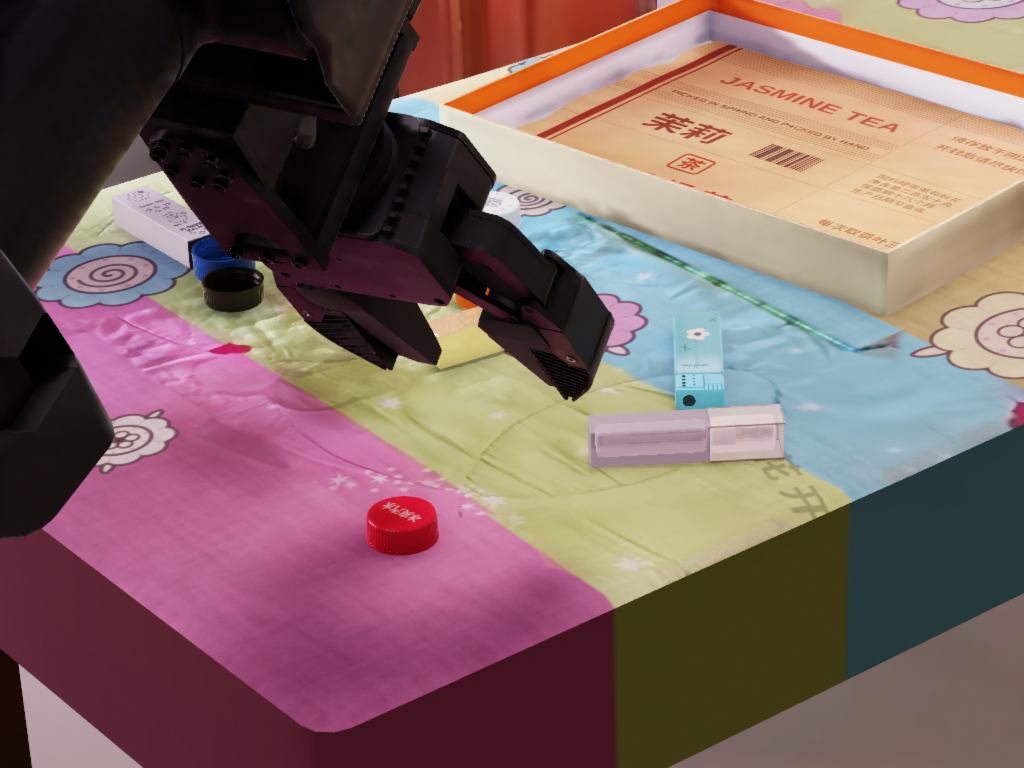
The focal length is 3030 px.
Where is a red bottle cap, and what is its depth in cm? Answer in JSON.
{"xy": [416, 517], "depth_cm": 128.6}
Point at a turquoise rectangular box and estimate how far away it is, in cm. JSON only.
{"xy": [691, 342], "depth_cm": 142.4}
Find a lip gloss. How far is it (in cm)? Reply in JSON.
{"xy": [635, 442], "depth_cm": 133.7}
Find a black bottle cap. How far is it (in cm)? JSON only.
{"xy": [223, 281], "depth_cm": 151.5}
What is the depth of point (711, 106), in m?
1.699
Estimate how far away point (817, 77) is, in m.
1.732
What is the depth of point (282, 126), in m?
1.029
